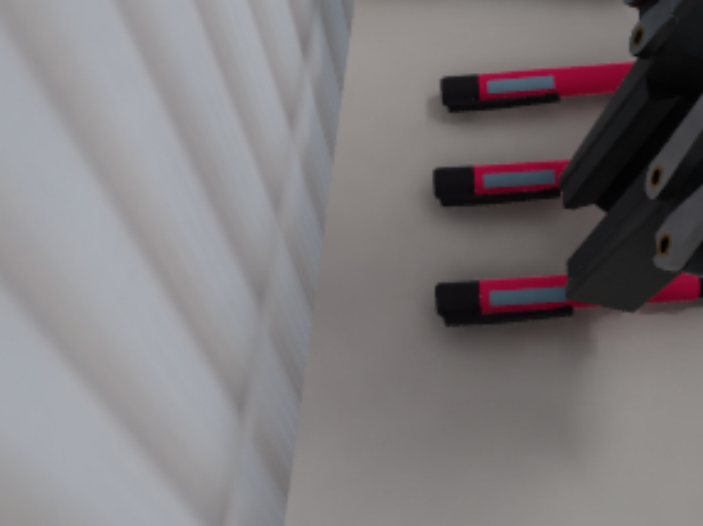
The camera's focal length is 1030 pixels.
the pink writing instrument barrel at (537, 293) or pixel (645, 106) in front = Pixel (645, 106)
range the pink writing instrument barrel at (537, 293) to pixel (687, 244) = 3.8 inches
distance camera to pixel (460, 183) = 13.5 inches
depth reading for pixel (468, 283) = 12.6 inches
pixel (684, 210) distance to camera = 8.8 inches
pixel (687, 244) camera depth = 8.7 inches
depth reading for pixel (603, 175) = 11.7 inches
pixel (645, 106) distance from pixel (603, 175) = 1.3 inches
